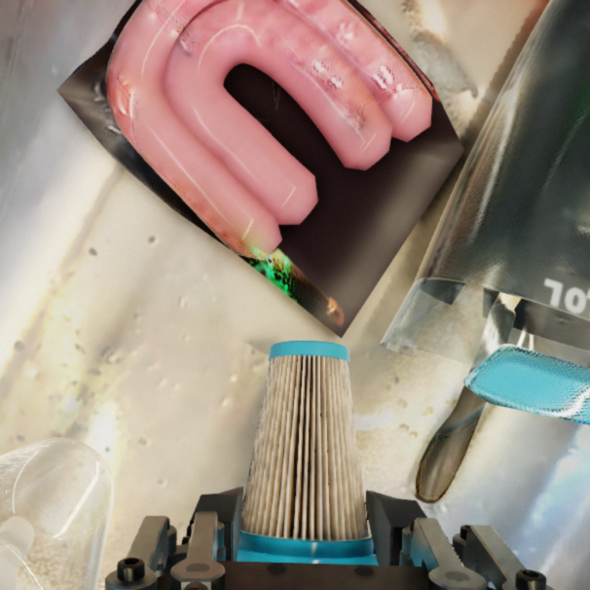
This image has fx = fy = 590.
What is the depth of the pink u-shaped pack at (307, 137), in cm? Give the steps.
True size ≈ 15.7 cm
Edge pixels: (133, 3), (417, 222)
Size in pixels = √((417 − 133)² + (222 − 3)²) = 359 px
Distance from the camera = focal length × true size / size in pixels = 590 × 15.7 / 359 = 25.8 cm
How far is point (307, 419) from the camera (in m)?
0.209
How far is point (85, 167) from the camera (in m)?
0.273
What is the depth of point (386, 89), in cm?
26.1
